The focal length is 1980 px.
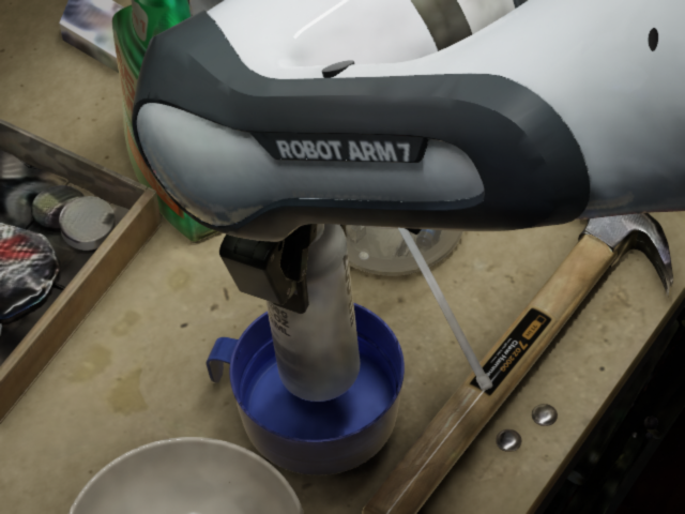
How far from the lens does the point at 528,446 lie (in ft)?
4.041

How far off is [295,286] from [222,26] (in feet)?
0.997

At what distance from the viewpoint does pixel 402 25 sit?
818mm

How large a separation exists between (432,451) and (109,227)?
10.76 inches

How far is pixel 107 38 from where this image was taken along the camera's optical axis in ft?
4.669

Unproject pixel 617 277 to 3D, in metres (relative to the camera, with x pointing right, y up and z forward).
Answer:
(0.181, -0.014, 1.307)

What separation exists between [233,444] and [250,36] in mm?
427

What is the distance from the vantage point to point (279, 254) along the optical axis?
103.1 cm

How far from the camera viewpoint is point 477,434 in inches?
48.38

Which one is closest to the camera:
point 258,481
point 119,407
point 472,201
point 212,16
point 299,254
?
point 472,201

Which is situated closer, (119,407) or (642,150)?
(642,150)

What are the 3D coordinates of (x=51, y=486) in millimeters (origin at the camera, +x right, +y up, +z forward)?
(-179, -142, 1223)

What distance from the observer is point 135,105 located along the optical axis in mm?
825

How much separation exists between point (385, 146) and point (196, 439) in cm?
50.1

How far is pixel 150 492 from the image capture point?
1.194m

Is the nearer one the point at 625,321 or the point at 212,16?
the point at 212,16

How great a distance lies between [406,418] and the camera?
1246 mm

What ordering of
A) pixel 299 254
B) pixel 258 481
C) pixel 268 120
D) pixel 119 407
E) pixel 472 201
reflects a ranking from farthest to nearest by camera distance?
pixel 119 407, pixel 258 481, pixel 299 254, pixel 268 120, pixel 472 201

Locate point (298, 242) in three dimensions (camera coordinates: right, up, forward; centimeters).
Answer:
(-2.4, 0.8, 106.2)

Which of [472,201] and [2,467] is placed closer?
[472,201]

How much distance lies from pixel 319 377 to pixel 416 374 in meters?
0.101

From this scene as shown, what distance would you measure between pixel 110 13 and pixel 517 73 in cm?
81.0

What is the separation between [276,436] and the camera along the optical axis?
3.890ft
